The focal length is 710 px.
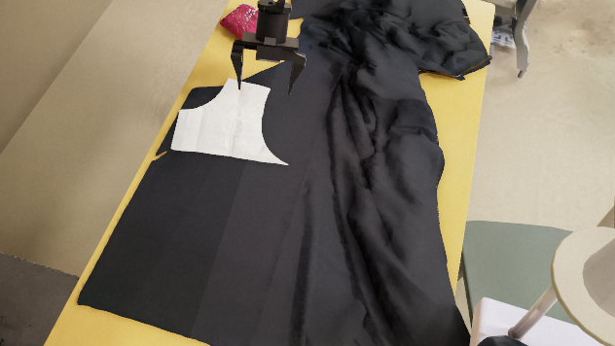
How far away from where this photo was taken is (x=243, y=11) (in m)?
1.489

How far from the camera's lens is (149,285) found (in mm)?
1116

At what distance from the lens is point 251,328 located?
1.098m

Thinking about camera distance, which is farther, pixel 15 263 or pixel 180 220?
pixel 15 263

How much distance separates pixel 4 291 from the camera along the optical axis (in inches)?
61.94

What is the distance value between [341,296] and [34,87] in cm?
152.5

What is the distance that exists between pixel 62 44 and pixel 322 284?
5.344ft

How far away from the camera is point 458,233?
1269 millimetres

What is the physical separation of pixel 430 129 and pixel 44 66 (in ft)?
4.871

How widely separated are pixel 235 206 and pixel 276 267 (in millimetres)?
137

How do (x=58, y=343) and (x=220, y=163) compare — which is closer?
(x=58, y=343)

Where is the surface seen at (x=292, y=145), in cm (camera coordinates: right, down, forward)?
(-2.8, -5.2, 133.1)

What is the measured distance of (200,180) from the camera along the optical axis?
125.2cm

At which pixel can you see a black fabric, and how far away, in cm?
(327,276), 117.1 cm

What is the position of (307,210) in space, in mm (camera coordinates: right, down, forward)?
(-1, 65, 1245)

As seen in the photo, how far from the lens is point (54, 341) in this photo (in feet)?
3.418

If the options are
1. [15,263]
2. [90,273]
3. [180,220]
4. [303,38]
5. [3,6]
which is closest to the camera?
[90,273]

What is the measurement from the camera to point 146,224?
1.181 metres
